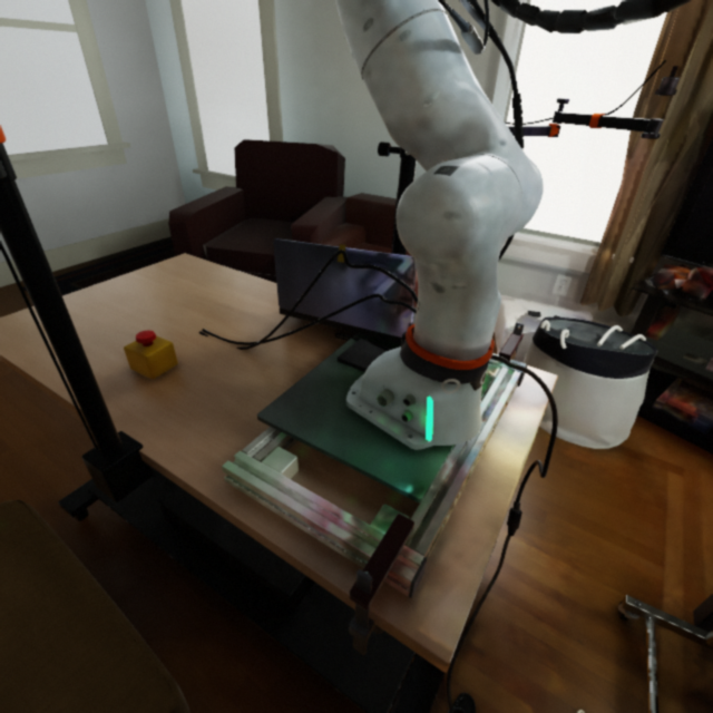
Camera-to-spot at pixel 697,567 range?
1297 mm from the camera.
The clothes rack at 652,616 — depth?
I'd estimate 1075 mm.
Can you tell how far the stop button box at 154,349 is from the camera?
I'd estimate 822 mm.
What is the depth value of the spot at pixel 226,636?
It's about 1105 mm away.
